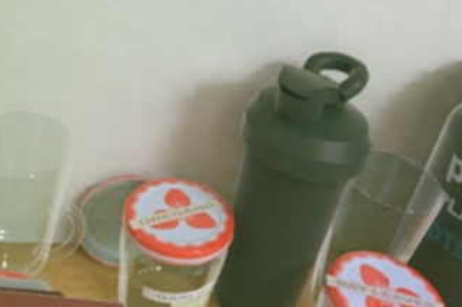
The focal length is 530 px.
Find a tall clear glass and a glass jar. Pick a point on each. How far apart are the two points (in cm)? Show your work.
Tall clear glass: at (9, 163), depth ≈ 38.3 cm
Glass jar: at (163, 287), depth ≈ 36.6 cm
Offset in the image plane ≈ 14.1 cm
Depth offset = 38.3 − 36.6 = 1.7 cm
Straight-line distance = √(offset in the image plane² + depth offset²) = √(14.1² + 1.7²) = 14.2 cm
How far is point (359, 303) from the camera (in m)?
0.34
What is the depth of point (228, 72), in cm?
41.4
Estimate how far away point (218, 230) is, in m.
0.38
